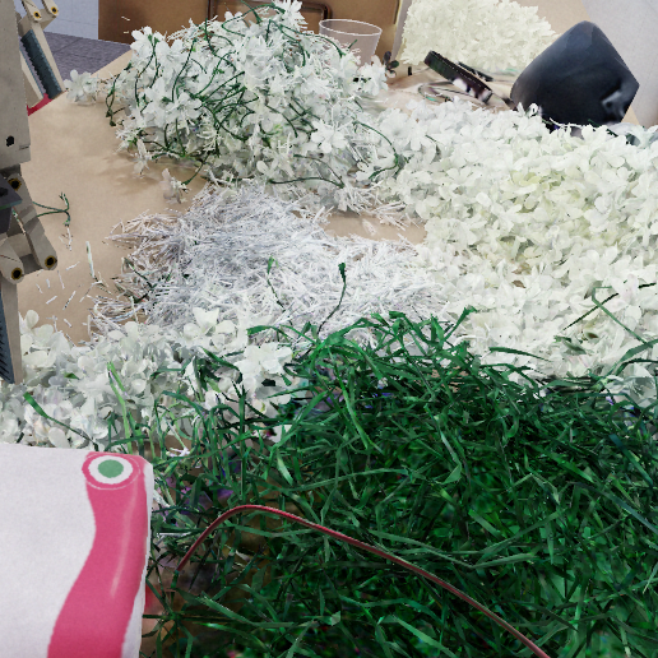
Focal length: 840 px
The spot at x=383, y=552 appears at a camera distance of 32 centimetres.
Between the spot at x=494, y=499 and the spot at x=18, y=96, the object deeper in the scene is the spot at x=494, y=499.
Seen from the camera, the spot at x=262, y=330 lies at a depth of 49 centimetres.
